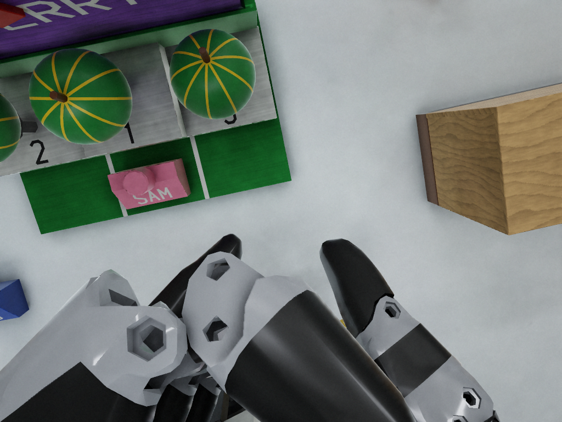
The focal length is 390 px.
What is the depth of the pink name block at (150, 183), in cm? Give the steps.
True size: about 4.5 cm
Edge pixels: (113, 192), (186, 176)
Size in pixels = sqrt((186 - 113)^2 + (192 - 176)^2) = 75 px
Distance from the camera = focal length * true size / size in pixels = 390 * 4.5 / 75 = 23.4 cm
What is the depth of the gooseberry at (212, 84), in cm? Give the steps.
True size: about 3.8 cm
Edge pixels: (212, 29), (212, 119)
Size in pixels = 119 - 29 = 90 px
Distance from the camera = focal length * true size / size in pixels = 390 * 3.8 / 90 = 16.5 cm
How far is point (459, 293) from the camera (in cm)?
29.9
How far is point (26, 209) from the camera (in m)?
0.268
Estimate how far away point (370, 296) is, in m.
0.105
